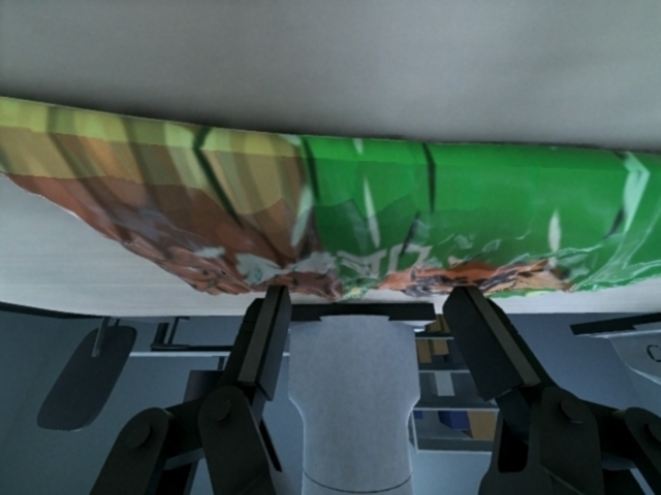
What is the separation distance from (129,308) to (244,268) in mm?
310

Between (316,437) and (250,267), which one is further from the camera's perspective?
(316,437)

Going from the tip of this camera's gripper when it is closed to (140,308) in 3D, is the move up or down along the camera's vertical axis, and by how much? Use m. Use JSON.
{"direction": "down", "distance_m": 0.056}

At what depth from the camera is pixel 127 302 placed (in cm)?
25.0

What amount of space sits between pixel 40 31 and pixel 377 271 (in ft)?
0.307

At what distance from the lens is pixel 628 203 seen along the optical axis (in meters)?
0.065

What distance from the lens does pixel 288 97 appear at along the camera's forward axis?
5.3 centimetres

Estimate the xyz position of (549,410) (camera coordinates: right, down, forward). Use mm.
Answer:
(58, 44, 61)

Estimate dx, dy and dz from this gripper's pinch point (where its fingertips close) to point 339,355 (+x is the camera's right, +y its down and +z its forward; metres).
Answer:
(-0.008, 0.088, 0.124)

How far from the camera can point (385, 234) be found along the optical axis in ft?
0.225

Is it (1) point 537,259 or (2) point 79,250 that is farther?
(2) point 79,250

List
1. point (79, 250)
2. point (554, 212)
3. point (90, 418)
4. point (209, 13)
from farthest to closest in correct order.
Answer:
1. point (90, 418)
2. point (79, 250)
3. point (554, 212)
4. point (209, 13)

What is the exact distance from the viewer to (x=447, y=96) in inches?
2.10

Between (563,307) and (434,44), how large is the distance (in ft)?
1.248

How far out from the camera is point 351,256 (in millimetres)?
73

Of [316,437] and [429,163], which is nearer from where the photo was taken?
[429,163]

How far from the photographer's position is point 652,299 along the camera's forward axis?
246 millimetres

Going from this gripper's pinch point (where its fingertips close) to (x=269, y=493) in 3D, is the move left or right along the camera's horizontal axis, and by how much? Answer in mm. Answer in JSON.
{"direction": "left", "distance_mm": 30}

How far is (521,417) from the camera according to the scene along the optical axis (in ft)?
0.225

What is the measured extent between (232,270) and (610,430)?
116 mm

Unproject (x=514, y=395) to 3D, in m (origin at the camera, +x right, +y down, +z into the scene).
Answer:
(0.057, 0.046, 0.070)

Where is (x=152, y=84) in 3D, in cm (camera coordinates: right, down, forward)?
(-3.9, -3.6, 5.1)

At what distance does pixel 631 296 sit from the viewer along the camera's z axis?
9.17 inches

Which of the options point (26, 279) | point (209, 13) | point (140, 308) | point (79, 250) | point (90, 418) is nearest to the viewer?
point (209, 13)

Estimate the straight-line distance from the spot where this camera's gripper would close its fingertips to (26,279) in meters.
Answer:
0.262

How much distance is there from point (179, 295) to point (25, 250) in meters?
0.107

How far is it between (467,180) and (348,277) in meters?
0.051
